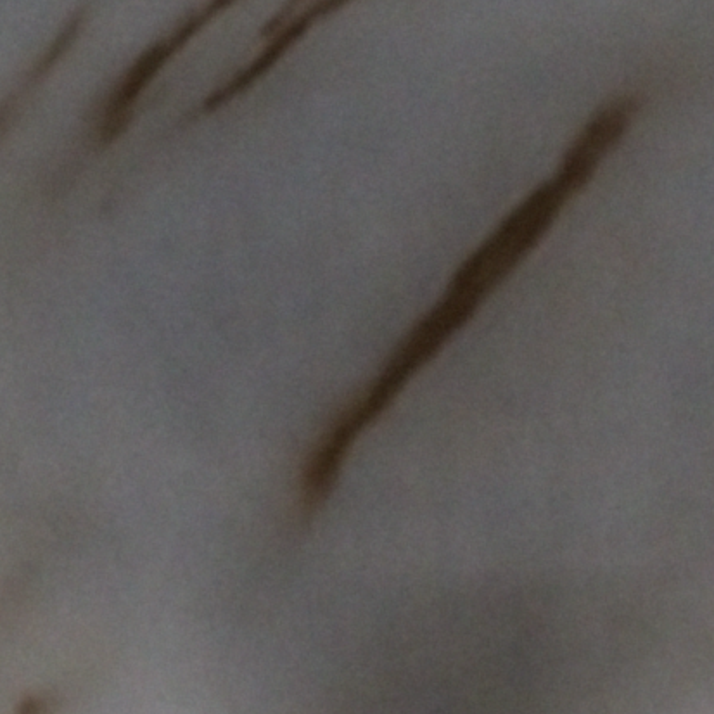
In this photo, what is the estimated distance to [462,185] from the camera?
4.94 inches

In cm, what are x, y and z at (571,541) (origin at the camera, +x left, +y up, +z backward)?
(-3.5, -3.0, -11.8)

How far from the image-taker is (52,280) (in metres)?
0.136

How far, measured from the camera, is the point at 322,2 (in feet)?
0.435

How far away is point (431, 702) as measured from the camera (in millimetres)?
119

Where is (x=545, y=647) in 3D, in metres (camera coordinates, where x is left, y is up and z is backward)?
(-0.031, -0.048, -0.117)

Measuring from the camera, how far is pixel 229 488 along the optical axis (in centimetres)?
12.8

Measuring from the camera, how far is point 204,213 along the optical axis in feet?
0.434

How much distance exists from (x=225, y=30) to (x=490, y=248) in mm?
66

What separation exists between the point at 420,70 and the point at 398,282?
0.039 meters

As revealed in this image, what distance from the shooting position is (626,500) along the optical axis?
11.7cm

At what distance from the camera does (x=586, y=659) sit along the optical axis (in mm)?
116

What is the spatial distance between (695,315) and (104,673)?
0.408ft

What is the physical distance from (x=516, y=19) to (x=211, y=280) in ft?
0.231

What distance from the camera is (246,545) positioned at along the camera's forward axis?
0.415 ft

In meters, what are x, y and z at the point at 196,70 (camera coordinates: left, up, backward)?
(0.031, 0.054, -0.135)
